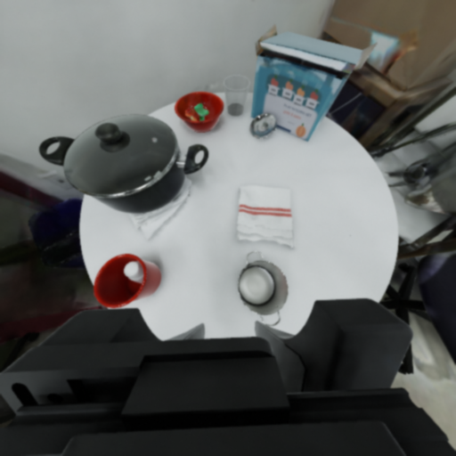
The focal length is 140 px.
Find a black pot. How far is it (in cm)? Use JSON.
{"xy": [130, 202], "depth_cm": 30.4}
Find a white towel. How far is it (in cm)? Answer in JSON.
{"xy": [270, 206], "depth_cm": 38.0}
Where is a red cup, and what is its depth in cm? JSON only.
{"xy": [122, 291], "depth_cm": 29.9}
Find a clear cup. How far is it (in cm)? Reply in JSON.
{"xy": [238, 104], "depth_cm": 49.5}
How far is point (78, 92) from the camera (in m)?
0.570
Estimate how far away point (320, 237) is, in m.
0.368
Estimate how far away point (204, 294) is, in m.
0.319
